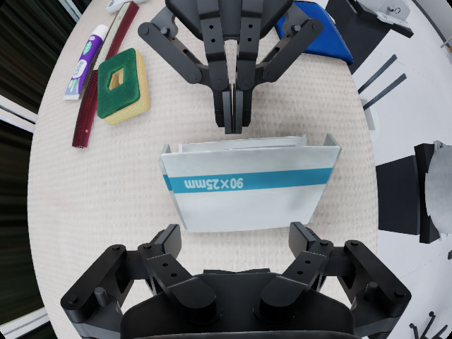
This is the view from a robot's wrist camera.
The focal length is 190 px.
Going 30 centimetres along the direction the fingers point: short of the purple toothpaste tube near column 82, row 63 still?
No.
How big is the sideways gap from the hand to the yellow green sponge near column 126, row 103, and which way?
13.4 centimetres left.
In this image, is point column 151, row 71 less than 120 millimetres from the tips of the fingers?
No.
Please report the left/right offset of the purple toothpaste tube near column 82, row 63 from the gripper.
27.0 centimetres left.
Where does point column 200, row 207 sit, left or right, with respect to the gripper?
Left.
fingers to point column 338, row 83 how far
Roughly 26.3 centimetres.
